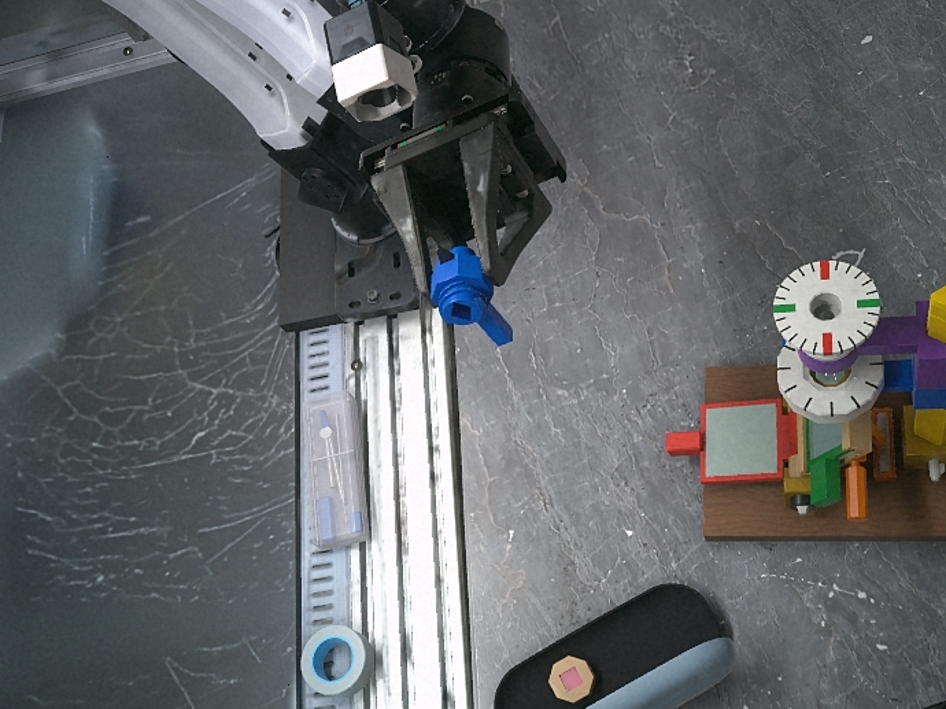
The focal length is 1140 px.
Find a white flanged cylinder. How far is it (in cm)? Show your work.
Pixel: (816, 318)
Edges: (791, 344), (863, 271)
Size in pixels = √((863 − 791)² + (344 − 271)²) = 103 px
Real size ≈ 5.7 cm
Distance from the camera = focal length × real size ÷ size in pixels = 1140 × 5.7 ÷ 103 = 63.1 cm
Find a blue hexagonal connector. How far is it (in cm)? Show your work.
Pixel: (459, 302)
Edges: (438, 310), (492, 283)
Size in pixels = √((492 − 438)² + (310 − 283)²) = 60 px
Real size ≈ 3.1 cm
Distance from the camera = focal length × real size ÷ size in pixels = 1140 × 3.1 ÷ 60 = 58.9 cm
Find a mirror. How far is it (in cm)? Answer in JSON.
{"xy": [742, 431], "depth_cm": 81.4}
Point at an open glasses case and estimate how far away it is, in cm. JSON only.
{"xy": [660, 638], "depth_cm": 80.2}
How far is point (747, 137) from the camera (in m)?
0.948
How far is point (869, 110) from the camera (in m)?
0.929
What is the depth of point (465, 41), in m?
0.668
